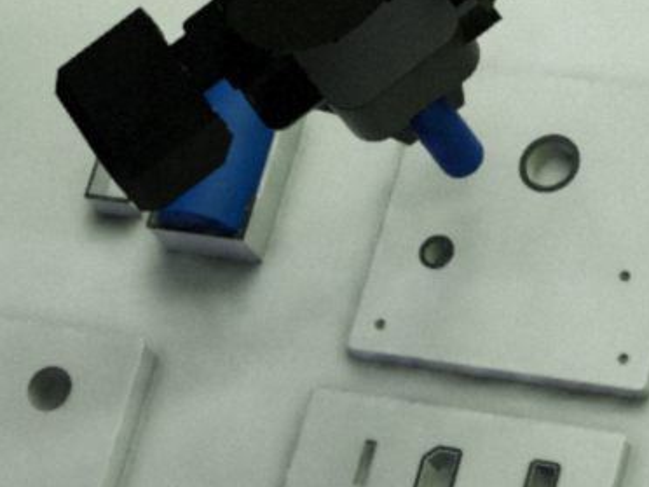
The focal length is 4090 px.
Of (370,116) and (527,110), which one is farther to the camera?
(527,110)

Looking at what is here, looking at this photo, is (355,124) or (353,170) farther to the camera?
(353,170)

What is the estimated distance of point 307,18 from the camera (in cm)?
117.4

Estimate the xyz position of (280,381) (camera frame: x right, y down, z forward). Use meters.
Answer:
(-0.015, 0.048, 1.420)

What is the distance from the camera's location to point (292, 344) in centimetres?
142.5

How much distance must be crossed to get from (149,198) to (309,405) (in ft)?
0.46

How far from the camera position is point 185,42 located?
4.268ft

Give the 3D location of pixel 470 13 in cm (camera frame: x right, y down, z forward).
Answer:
(4.4, -6.9, 122.9)

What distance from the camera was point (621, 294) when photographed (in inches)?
54.23

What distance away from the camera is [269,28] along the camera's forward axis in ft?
3.84

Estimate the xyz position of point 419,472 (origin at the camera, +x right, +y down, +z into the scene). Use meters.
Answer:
(0.032, 0.077, 1.377)

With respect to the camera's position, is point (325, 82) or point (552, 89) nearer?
point (325, 82)

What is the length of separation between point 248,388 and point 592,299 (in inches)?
5.05

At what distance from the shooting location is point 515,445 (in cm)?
136.8

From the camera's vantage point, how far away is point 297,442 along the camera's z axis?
139.8 cm

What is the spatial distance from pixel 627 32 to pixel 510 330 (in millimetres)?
119

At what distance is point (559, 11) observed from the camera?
4.730 feet

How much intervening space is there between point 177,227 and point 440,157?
10.9cm

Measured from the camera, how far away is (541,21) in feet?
4.73

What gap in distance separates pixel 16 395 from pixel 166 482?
64 millimetres

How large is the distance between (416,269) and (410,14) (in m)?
0.19
